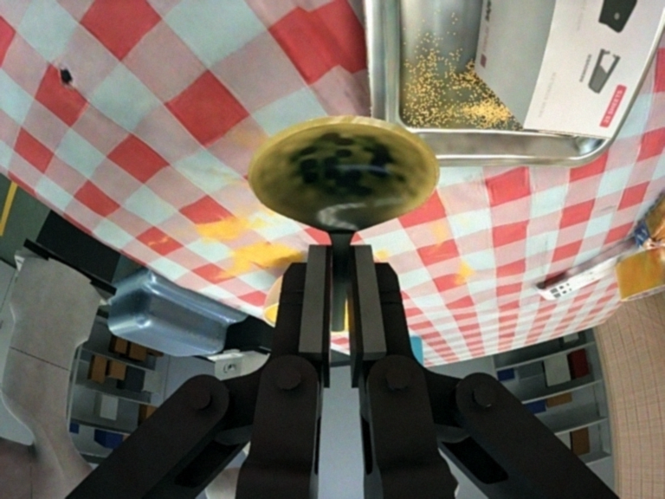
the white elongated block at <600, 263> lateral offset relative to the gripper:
359 millimetres to the right
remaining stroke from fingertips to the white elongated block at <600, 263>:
147 millimetres
